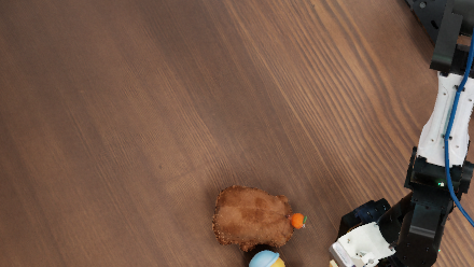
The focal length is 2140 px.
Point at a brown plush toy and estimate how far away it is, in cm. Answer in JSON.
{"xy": [242, 213], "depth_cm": 301.6}
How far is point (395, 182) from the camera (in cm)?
311.7
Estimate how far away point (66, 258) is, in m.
3.07
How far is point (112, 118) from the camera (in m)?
3.13
